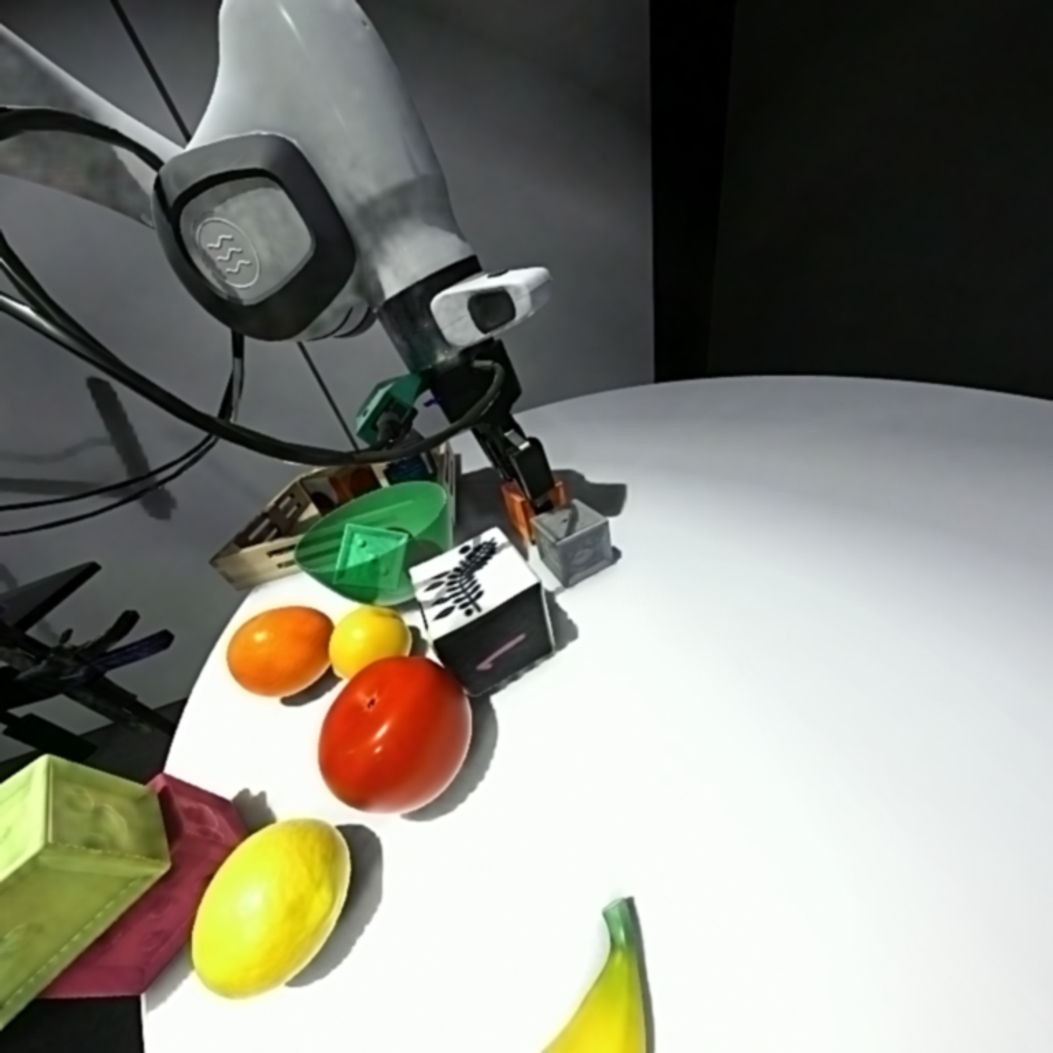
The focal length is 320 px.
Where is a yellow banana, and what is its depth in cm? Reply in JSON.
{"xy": [587, 1029], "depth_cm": 10.5}
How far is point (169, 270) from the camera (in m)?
0.70
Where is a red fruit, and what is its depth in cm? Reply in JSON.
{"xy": [366, 736], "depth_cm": 15.1}
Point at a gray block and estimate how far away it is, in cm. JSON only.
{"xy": [580, 539], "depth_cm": 28.4}
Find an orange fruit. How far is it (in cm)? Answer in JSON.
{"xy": [270, 649], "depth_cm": 23.4}
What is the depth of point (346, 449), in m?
0.96
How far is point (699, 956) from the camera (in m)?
0.13
